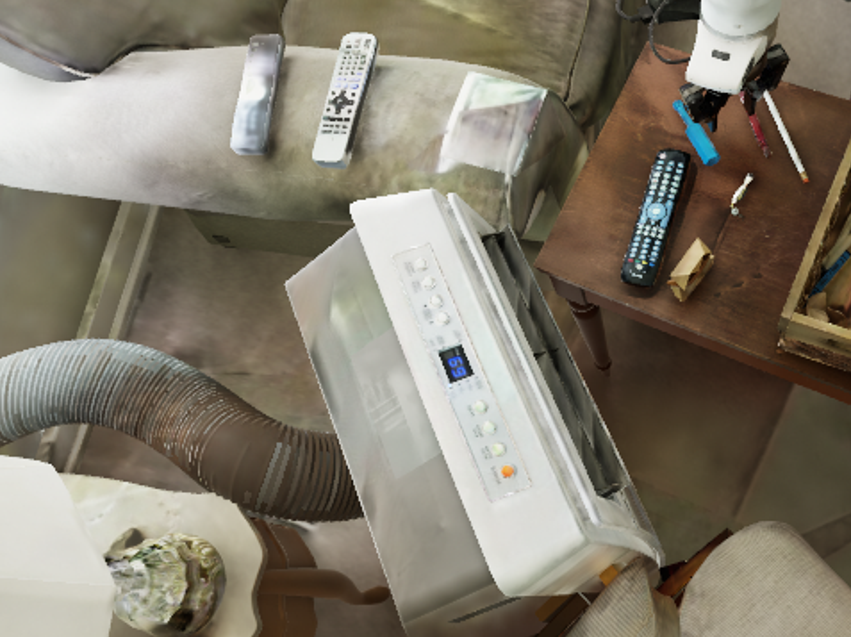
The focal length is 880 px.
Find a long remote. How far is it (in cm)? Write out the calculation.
Location: (639, 273)
Opposite edges: (635, 287), (676, 149)
Size in the image = √((676 - 635)² + (287 - 149)²) = 144 px
True size ≈ 20.8 cm
Distance = focal length · true size / size in the image = 880 · 20.8 / 144 = 127.1 cm
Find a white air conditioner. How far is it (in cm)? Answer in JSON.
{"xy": [452, 468], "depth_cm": 91.1}
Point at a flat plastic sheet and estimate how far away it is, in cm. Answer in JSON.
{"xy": [486, 116], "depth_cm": 117.5}
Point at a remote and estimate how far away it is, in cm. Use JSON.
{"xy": [332, 150], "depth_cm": 117.3}
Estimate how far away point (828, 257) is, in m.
1.135
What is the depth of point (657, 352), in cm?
176.8
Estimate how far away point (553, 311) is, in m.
1.839
